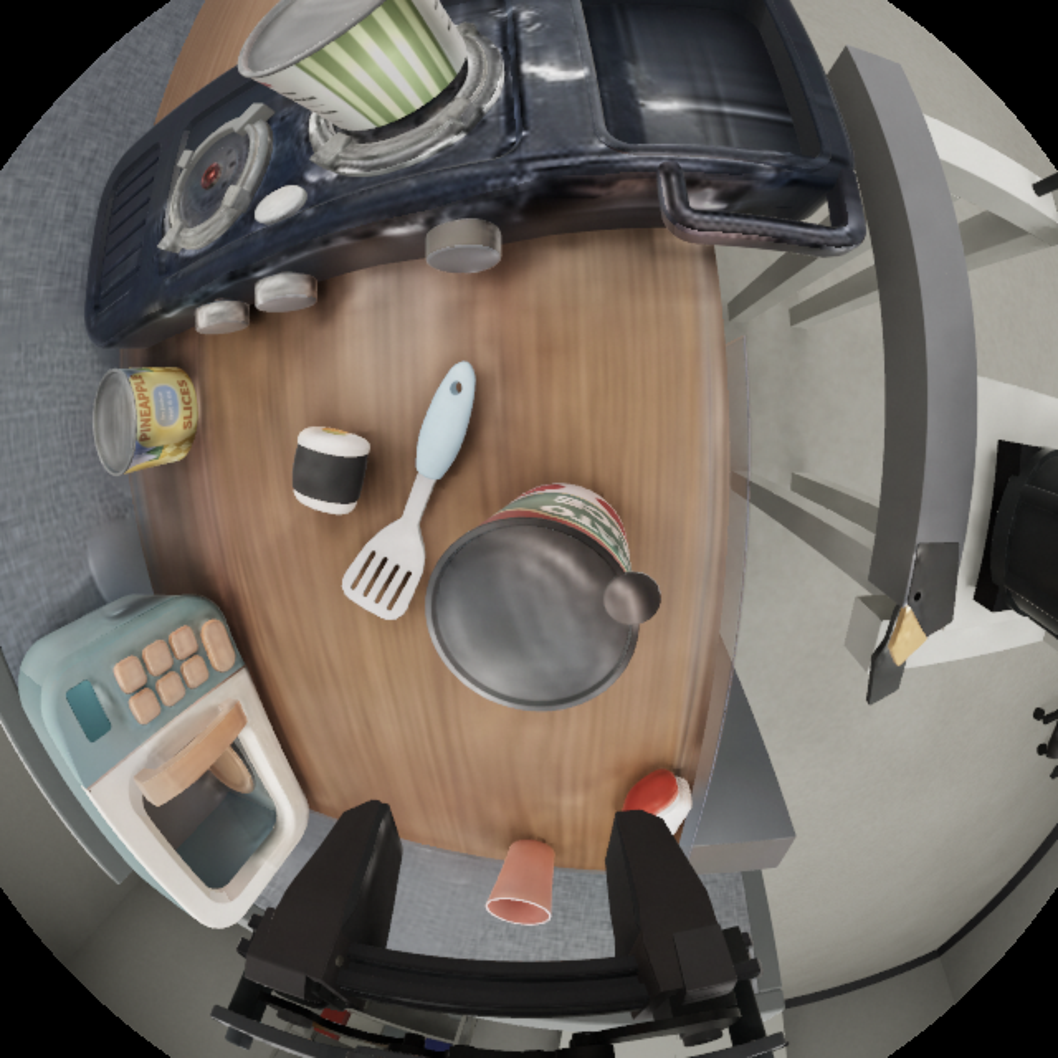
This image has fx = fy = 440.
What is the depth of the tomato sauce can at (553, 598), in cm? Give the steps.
True span ≈ 6.8 cm
Edge pixels: (449, 670), (628, 548)
Apparent span = √((628 − 449)² + (670 − 548)²) = 217 px
Depth = focal length × true span ÷ apparent span = 440 × 6.8 ÷ 217 = 13.8 cm
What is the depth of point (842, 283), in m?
0.498
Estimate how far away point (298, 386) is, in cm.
19.6
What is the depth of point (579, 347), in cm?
17.0
